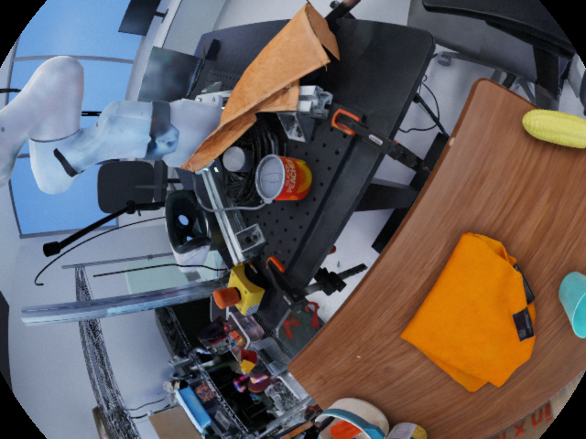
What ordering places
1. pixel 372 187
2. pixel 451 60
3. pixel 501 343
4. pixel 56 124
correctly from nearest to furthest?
1. pixel 501 343
2. pixel 56 124
3. pixel 372 187
4. pixel 451 60

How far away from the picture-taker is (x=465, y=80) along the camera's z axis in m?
0.646

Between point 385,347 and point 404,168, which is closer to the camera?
point 385,347

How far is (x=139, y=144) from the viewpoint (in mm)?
317

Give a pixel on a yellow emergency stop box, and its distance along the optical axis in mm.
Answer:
(248, 291), 396 mm

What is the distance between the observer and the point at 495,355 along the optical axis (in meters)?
0.147

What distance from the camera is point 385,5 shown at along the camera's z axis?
789 mm

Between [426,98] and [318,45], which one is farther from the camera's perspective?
[426,98]

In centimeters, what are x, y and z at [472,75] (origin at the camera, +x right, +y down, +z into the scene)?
(77.1, -61.8, 61.5)

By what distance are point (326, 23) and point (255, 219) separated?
38.1 centimetres

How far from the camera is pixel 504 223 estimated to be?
0.536ft

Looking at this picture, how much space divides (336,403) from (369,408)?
61mm

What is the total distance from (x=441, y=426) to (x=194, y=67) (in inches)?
47.07

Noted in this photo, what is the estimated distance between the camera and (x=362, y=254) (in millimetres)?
1099

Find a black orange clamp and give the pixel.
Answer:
(296, 294)

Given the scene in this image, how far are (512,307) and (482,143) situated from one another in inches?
6.81

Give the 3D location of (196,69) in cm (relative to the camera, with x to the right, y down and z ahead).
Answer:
(-37.7, -58.8, 69.7)

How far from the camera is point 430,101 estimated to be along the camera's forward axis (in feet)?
2.556

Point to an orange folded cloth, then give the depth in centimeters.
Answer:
[467,332], 17.5 centimeters

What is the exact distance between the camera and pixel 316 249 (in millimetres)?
350
